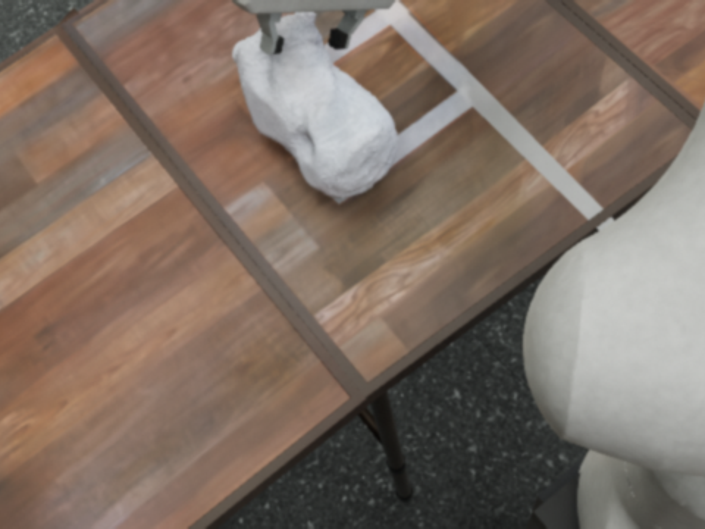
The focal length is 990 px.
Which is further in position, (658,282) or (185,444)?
(185,444)

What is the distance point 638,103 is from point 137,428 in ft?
2.031

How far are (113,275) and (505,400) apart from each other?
83.1cm

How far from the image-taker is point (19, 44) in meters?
2.081

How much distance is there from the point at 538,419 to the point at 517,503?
0.468ft

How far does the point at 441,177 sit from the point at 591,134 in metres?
0.165

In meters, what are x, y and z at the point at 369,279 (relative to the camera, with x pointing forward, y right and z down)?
(1.010, 0.017, 0.016)

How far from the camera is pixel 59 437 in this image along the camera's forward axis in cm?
97.6

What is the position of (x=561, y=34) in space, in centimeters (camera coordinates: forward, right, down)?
(110.8, 23.3, -25.6)

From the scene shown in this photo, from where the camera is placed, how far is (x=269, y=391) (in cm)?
97.3

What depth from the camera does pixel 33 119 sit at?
113.5cm

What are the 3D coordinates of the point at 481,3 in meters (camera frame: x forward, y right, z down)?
(1.137, 0.147, -0.298)

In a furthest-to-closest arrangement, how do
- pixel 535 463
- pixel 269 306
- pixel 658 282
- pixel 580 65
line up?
pixel 535 463 → pixel 580 65 → pixel 269 306 → pixel 658 282

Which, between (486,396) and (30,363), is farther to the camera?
(486,396)

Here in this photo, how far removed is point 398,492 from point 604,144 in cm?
73.5

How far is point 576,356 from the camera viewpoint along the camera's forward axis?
1.382 feet

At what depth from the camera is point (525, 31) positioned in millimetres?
1115

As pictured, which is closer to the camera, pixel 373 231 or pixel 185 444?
pixel 185 444

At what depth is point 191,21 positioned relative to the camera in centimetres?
116.9

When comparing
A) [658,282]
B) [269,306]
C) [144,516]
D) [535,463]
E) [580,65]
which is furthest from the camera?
[535,463]

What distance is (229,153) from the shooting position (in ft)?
3.573

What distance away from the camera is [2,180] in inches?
43.53

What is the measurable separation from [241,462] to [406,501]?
2.344ft
